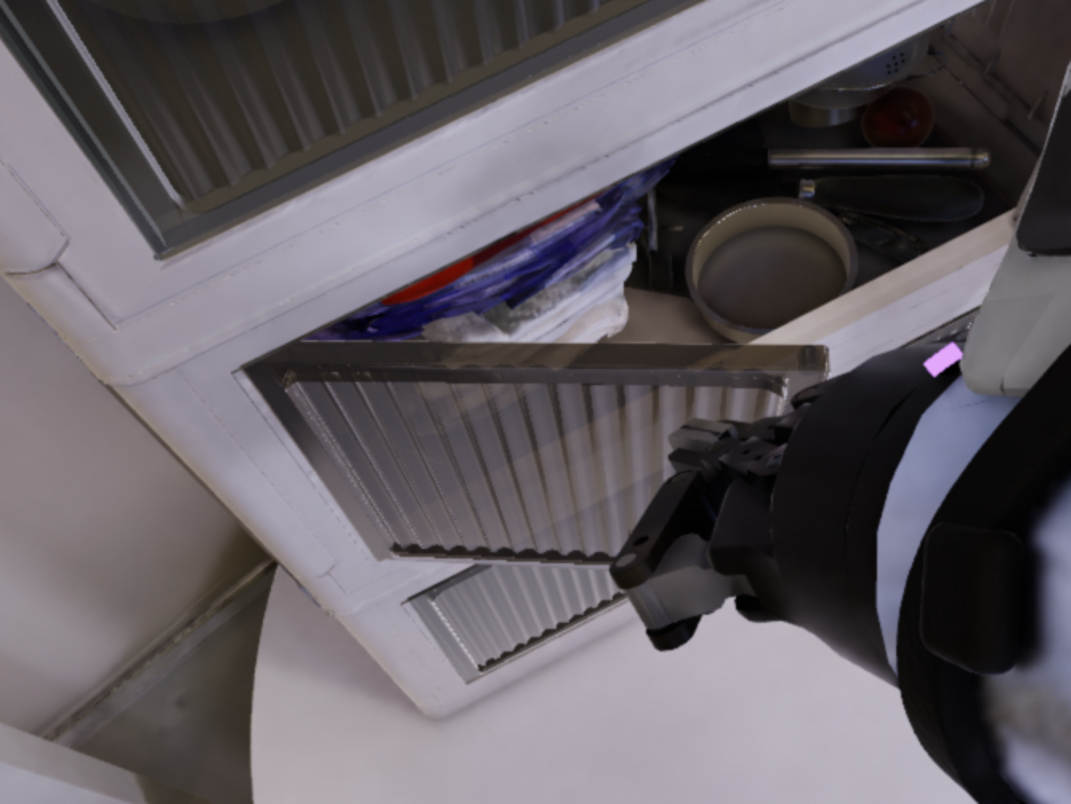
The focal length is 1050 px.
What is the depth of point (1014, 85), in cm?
58.1
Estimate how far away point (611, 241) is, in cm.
55.0
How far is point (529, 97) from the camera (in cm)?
31.6
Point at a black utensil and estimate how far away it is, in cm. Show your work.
Pixel: (945, 198)
Opposite edges: (659, 190), (982, 199)
Size in pixels = sqrt((982 - 659)**2 + (199 - 190)**2) = 323 px
Physical size ~ 18.0 cm
Distance from the camera = focal length * physical size / size in pixels = 1050 * 18.0 / 323 = 58.5 cm
